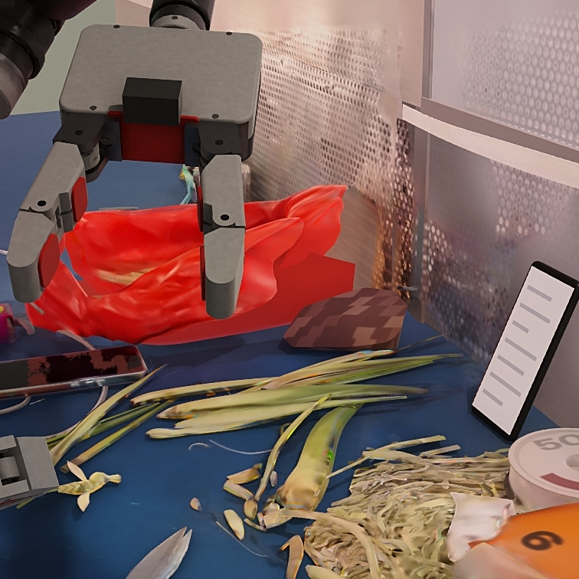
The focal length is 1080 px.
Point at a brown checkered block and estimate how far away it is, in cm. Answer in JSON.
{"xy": [361, 316], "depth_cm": 119.9}
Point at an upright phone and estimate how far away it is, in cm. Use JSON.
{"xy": [534, 318], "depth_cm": 99.7}
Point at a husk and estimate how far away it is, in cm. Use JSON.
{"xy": [107, 424], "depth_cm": 105.0}
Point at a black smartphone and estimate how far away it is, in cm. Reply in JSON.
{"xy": [39, 383], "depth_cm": 111.8}
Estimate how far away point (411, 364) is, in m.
1.150
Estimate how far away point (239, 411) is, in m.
1.048
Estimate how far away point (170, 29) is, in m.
0.860
